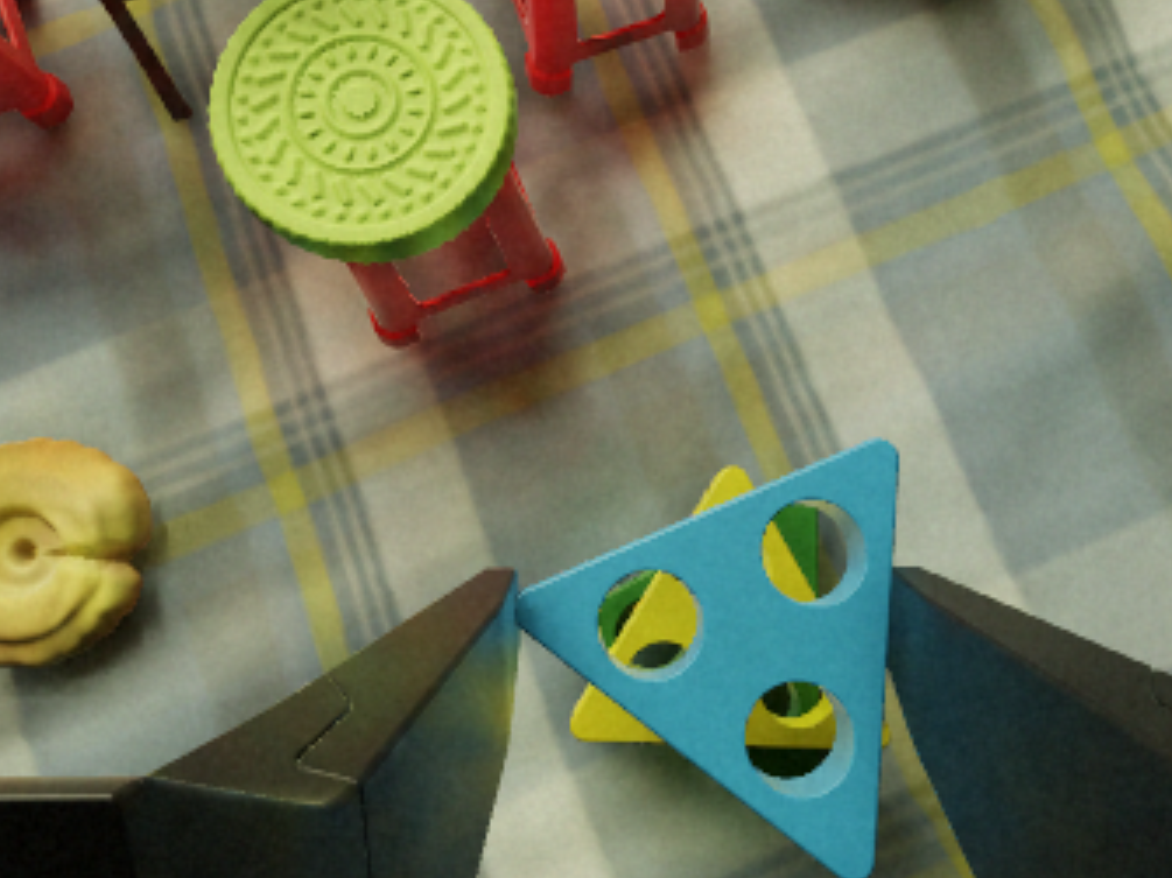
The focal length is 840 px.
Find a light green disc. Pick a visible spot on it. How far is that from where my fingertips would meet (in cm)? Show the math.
Where the fingertips would meet: at (691, 612), depth ~ 10.8 cm
Light green disc: at (309, 103), depth ~ 12.1 cm
Ahead = object depth - fingertip depth = 12.1 - 10.8 = 1.3 cm
Right of the fingertips ~ -5.4 cm
Down from the fingertips ~ -6.9 cm
Distance = sqrt(ahead**2 + right**2 + down**2) = sqrt(1.3**2 + (-5.4)**2 + (-6.9)**2) = 8.9 cm
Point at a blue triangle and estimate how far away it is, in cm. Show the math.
Location: (715, 715)
Opposite edges: (538, 641), (888, 662)
Apparent span = sqrt((888 - 538)**2 + (662 - 641)**2) = 351 px
Physical span ~ 4.2 cm
Distance = focal length * physical span / apparent span = 840 * 4.2 / 351 = 10.1 cm
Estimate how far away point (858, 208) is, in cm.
16.9
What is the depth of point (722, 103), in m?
0.17
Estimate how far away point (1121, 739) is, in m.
0.06
